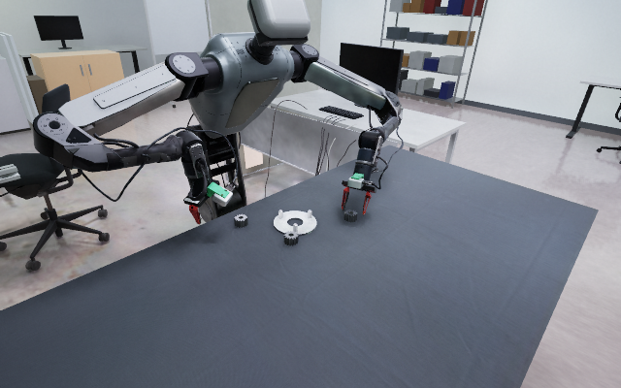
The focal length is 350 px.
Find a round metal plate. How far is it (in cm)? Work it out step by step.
Location: (287, 216)
Edges: (273, 223), (316, 223)
Span in pixels = 316 - 273 = 43 px
Actual span ≈ 13.4 cm
Distance = focal length * actual span / span in pixels = 350 * 13.4 / 43 = 109.1 cm
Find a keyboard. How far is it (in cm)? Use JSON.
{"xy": [346, 113], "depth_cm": 273.4}
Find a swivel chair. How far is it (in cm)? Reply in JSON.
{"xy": [43, 175], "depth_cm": 211.8}
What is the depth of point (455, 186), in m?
1.404
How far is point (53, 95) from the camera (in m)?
2.006
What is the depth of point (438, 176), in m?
1.488
